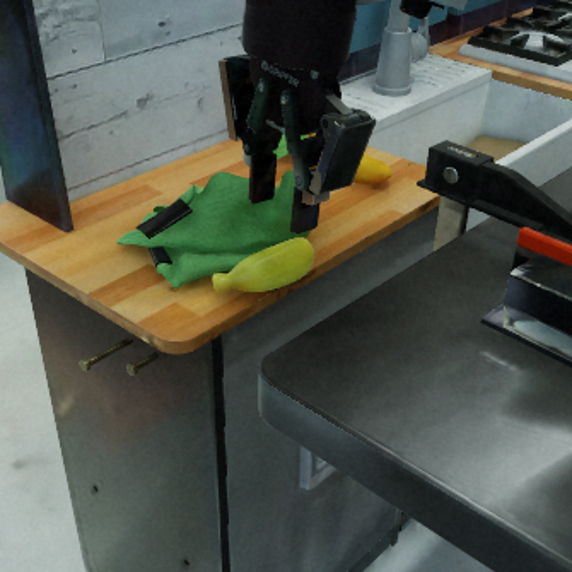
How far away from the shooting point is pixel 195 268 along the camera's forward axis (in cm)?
67.8

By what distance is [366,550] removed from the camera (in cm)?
109.2

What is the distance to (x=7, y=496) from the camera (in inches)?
48.66

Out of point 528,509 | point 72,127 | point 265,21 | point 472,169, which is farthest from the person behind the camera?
point 72,127

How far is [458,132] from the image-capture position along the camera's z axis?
115.5 cm

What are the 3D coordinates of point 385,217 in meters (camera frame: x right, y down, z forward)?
(0.093, -0.063, 0.787)

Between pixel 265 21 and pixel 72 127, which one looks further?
pixel 72 127

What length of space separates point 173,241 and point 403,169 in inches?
11.28

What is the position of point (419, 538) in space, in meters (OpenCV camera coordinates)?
(0.194, 0.367, 1.178)

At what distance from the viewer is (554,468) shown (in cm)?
32.0

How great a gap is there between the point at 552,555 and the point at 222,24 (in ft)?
2.330

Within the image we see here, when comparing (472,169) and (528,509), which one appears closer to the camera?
(528,509)

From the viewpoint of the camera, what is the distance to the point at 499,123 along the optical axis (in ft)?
3.858

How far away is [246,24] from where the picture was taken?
551mm

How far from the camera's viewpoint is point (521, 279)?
0.401 metres

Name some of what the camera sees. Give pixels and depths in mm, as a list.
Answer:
- yellow banana (289, 258): 666 mm

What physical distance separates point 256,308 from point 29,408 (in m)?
0.872

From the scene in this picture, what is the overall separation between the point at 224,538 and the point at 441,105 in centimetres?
61.9
